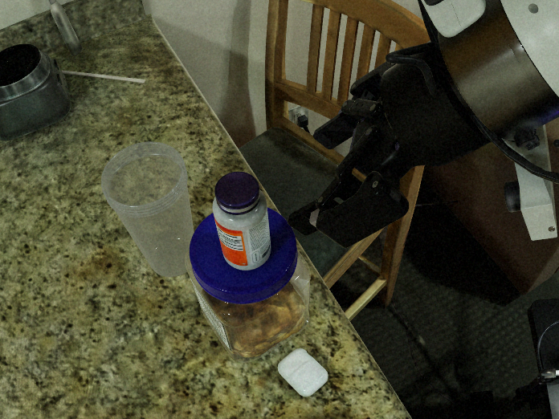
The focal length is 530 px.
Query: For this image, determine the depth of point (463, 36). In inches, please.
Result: Roughly 10.7 inches
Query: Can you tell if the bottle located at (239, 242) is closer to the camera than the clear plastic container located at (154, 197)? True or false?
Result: True
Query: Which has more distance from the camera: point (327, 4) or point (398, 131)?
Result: Point (327, 4)
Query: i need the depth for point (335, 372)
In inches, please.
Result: Roughly 25.4 inches
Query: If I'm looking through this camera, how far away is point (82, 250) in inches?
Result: Roughly 30.2 inches
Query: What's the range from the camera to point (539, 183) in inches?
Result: Roughly 12.1 inches
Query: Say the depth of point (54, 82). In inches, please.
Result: Roughly 35.7 inches
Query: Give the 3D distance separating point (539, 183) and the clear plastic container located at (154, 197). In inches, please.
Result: Roughly 20.4 inches
